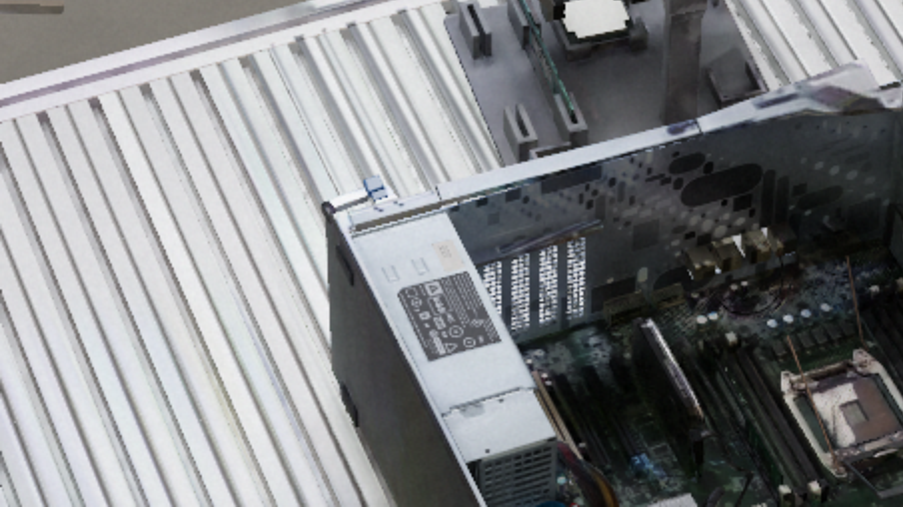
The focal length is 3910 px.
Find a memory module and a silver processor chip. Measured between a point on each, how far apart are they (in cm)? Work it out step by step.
Memory module: at (542, 56), depth ≈ 291.0 cm
Silver processor chip: at (614, 20), depth ≈ 295.1 cm
Difference across the image ≈ 6.1 cm
Depth difference = 295.1 − 291.0 = 4.1 cm
Straight-line distance = √(difference across the image² + depth difference²) = √(6.1² + 4.1²) = 7.3 cm
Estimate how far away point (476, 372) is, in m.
2.491
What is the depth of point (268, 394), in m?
2.709
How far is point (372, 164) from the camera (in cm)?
286.8
